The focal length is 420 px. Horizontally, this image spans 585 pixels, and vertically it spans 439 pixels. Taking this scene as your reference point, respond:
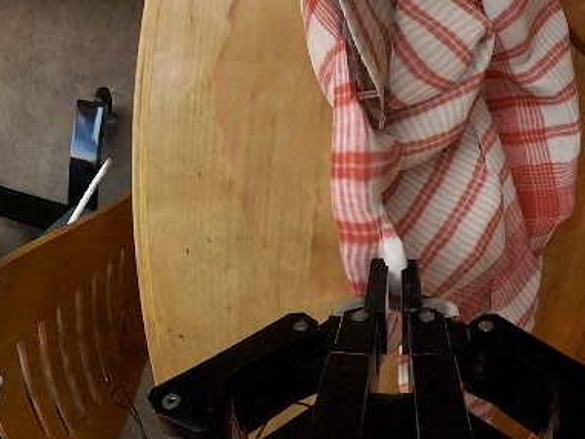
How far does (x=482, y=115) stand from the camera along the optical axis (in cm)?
26.4

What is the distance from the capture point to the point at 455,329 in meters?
0.125

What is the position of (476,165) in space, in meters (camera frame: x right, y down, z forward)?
(0.127, -0.036, 0.264)

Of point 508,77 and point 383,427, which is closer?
point 383,427

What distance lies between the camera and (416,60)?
0.647ft

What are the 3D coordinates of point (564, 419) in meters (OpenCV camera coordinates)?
(0.060, 0.052, 0.076)

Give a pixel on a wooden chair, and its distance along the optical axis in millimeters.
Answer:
(111, 315), 577 millimeters

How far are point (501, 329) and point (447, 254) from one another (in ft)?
0.516

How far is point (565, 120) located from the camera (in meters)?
0.250

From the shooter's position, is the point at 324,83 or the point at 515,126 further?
the point at 515,126

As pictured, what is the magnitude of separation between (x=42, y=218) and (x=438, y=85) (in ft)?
3.426

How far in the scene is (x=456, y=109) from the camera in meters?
0.213

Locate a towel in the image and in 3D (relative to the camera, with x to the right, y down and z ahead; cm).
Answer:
(423, 128), at (7.2, -5.1, 21.8)

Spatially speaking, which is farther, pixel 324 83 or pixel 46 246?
pixel 46 246

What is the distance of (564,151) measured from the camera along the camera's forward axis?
260mm

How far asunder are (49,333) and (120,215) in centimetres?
17.9

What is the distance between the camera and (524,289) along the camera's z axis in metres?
0.294

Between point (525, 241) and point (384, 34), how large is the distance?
0.203 m

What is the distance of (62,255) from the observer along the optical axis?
39.5 cm
